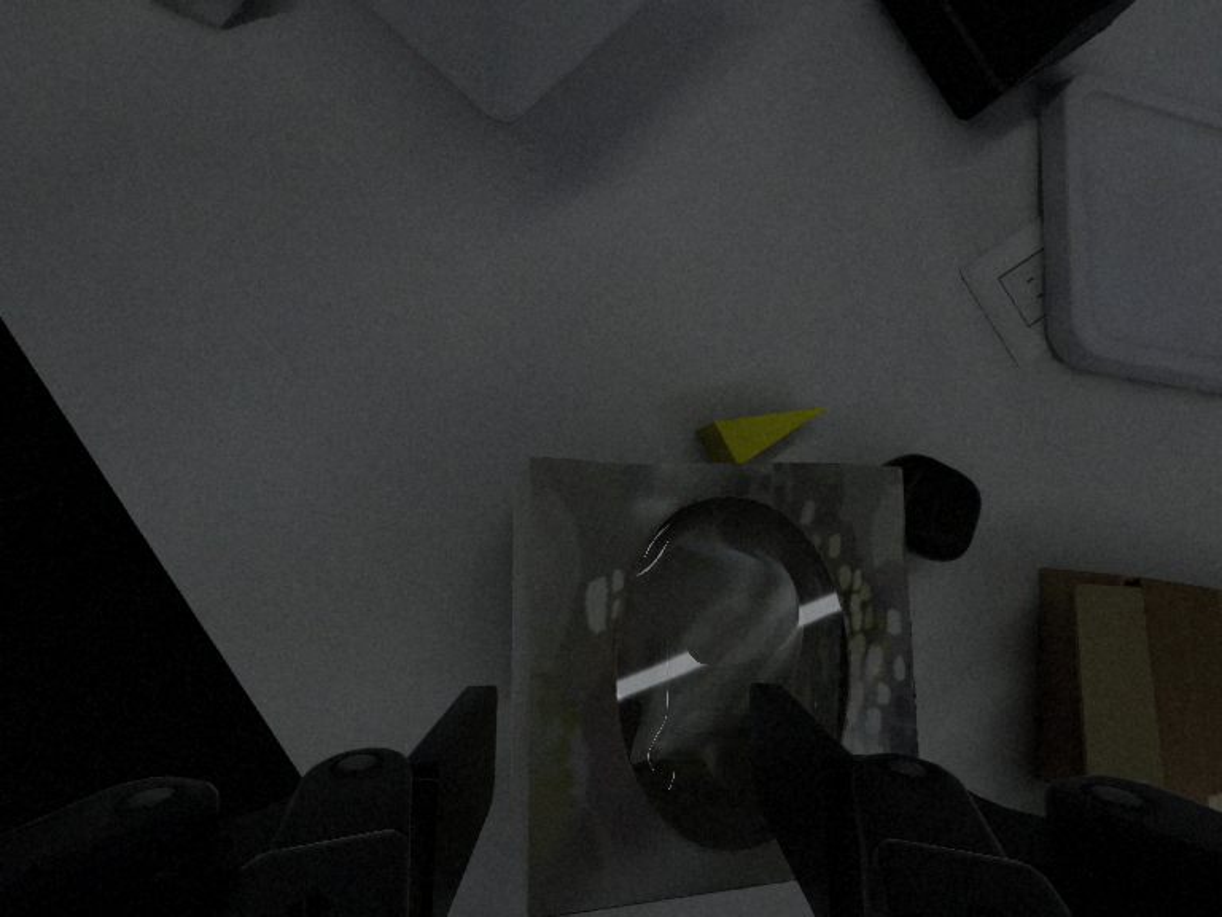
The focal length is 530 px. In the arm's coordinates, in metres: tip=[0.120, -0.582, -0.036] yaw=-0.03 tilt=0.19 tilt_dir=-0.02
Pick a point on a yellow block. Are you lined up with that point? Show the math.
Yellow block: at (731, 438)
Going straight down, the gripper lands at: (600, 690)
Gap right in the image ≈ 0.084 m
Gap up in the image ≈ 0.084 m
Image right, in the arm's axes = (cos(yaw), sin(yaw)) = (cos(-0.03), sin(-0.03)) = (1.000, -0.030)
Image up, in the arm's axes = (-sin(yaw), cos(yaw)) = (0.030, 1.000)
Move = gap right × image right + gap up × image up = 0.084 × (1.000, -0.030) + 0.084 × (0.030, 1.000) = (0.087, 0.081) m
New position = tip + move = (0.120, -0.582) + (0.087, 0.081) = (0.207, -0.501) m
Distance to move = √(0.087² + 0.081²) = 0.119 m
Lined up (within 0.02 m)? 0.119 ≥ 0.02, so no
